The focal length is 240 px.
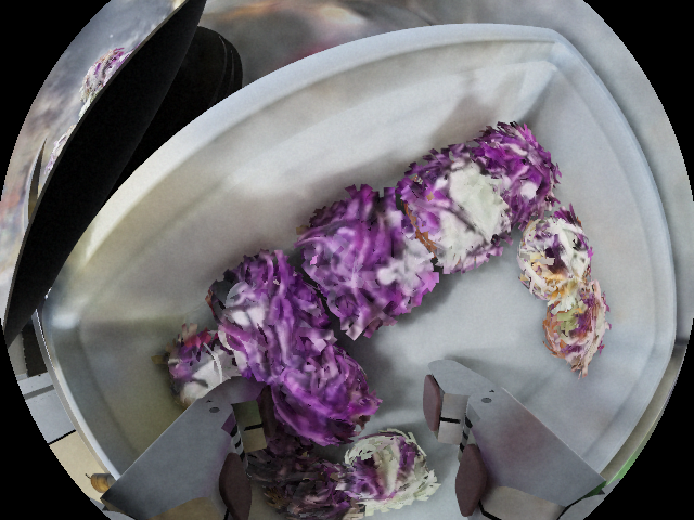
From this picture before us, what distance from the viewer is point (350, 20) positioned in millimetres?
181

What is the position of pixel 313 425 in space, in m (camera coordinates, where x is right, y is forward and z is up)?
(-0.018, 0.112, -0.091)

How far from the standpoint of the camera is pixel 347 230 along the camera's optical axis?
0.119 metres

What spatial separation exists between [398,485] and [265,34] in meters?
0.437

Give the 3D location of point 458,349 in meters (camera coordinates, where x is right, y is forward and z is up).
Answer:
(0.085, 0.163, -0.068)

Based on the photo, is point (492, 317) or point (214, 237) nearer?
point (214, 237)

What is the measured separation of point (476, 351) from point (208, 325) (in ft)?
0.695

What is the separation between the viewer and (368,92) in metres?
0.077

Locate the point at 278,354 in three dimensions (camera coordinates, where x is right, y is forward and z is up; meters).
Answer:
(-0.035, 0.114, -0.049)

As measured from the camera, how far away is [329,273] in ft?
0.400

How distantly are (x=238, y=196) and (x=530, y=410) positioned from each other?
0.861ft

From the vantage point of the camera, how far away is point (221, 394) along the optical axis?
99mm

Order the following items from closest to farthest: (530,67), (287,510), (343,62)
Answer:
1. (343,62)
2. (530,67)
3. (287,510)

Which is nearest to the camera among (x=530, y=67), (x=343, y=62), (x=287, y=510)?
(x=343, y=62)

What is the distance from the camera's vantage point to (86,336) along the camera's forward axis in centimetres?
7.8

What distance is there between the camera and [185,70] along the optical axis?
0.543 feet

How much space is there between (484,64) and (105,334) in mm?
265

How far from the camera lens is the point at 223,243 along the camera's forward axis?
110 mm

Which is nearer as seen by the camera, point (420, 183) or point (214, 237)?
point (214, 237)

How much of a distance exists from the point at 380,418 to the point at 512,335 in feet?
0.420

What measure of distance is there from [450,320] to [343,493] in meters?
0.158

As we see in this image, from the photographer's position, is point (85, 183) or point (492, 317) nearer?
point (85, 183)

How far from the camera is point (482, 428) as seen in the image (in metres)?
0.064
